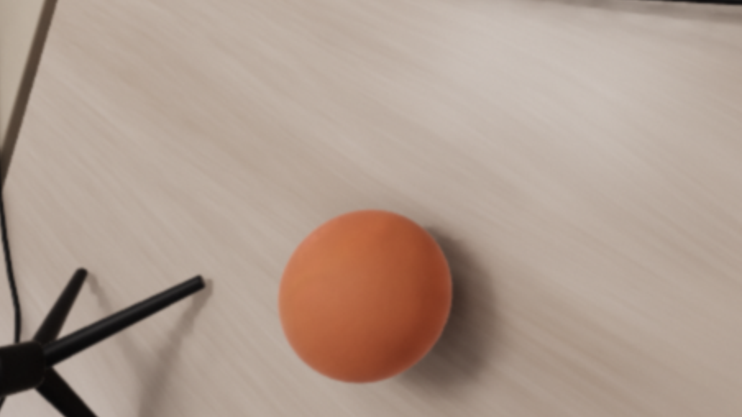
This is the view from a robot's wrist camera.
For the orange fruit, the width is 6.9 cm.
